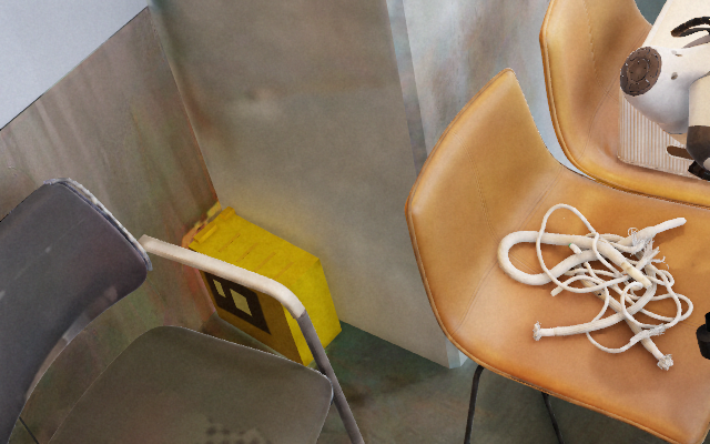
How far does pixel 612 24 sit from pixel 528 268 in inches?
20.84

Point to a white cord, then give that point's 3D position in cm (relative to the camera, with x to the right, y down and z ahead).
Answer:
(658, 329), at (47.3, 16.7, 177.9)

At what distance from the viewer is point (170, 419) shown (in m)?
2.146

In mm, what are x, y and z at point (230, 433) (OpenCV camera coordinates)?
(-229, 388, 2094)

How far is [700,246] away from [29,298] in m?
1.163

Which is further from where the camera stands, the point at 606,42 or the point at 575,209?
the point at 606,42

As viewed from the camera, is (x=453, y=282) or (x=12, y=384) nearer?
(x=453, y=282)

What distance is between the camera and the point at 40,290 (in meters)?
2.047

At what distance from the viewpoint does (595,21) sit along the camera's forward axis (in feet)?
6.758

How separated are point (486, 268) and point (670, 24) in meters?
0.559

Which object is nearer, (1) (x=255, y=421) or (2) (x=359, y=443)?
(1) (x=255, y=421)

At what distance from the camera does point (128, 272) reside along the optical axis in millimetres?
2154

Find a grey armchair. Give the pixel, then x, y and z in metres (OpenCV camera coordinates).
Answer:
(69,245), at (-0.520, 0.043, 2.075)

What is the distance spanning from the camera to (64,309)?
82.02 inches

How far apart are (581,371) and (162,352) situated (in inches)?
34.63

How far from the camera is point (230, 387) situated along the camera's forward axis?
216.2 cm

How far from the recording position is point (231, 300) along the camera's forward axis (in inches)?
107.84

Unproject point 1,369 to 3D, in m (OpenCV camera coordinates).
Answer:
(-0.616, 0.256, 1.987)

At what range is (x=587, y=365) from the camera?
1.764 m

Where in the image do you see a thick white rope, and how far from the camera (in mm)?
(513,273), 1892 mm
